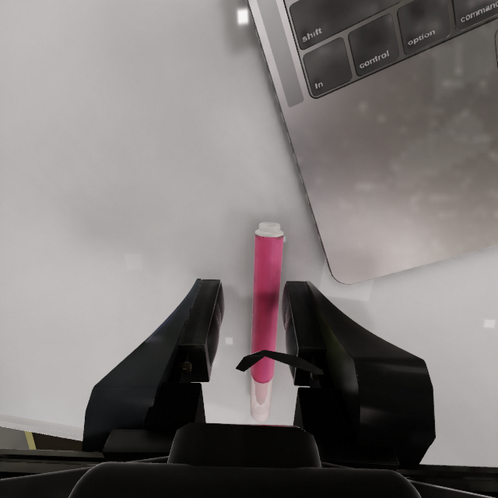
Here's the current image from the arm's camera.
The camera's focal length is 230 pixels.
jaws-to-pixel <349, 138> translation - 1.6 inches to the right / 3.0 inches up / 0.5 inches forward.
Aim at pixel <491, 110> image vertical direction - Up.
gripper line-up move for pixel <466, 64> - 3.2 inches to the right / 4.0 inches up.
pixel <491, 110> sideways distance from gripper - 3.7 inches to the right.
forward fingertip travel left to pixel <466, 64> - 0.5 inches.
